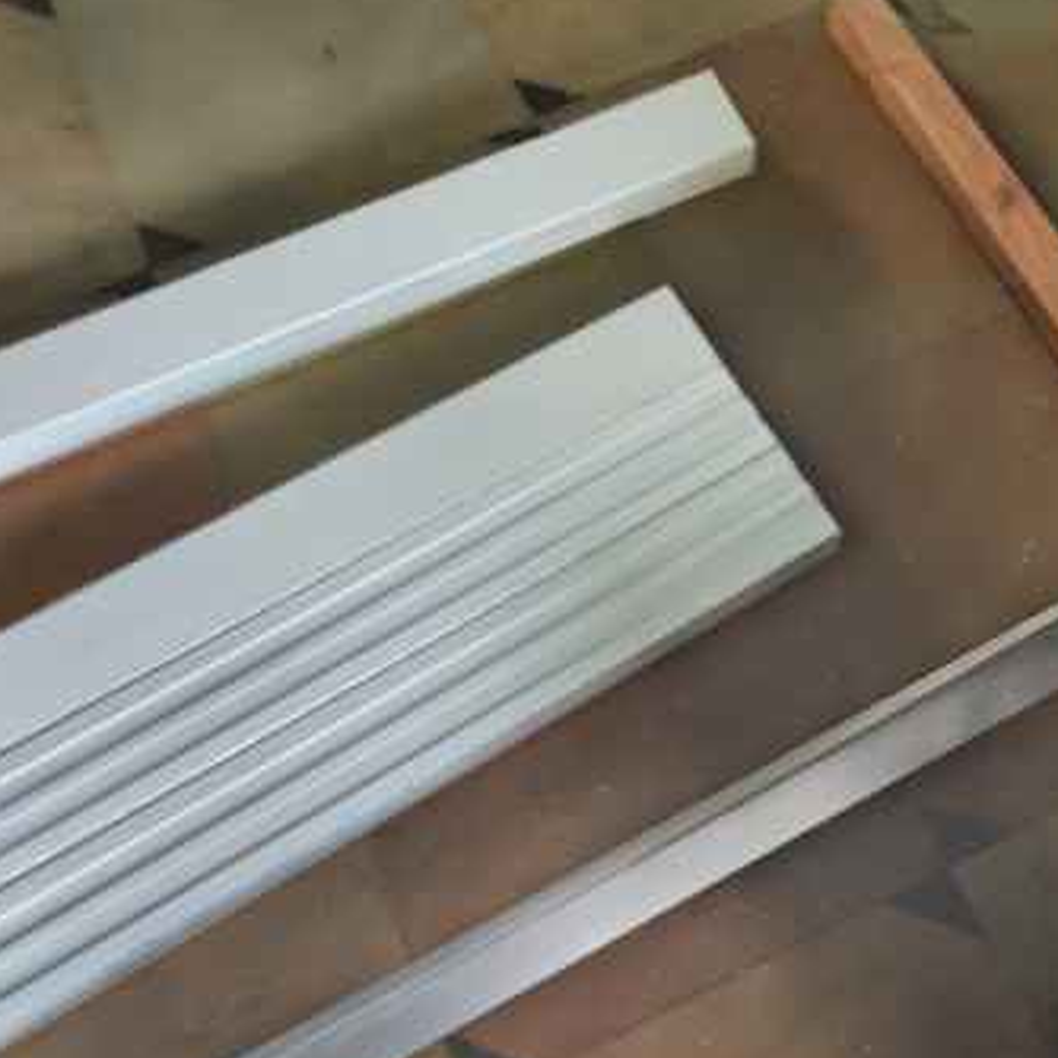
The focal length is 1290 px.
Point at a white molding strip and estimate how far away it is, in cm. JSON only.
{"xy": [484, 223], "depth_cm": 90.1}
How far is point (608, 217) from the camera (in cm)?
92.4
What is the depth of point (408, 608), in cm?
79.4
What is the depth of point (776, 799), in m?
0.744
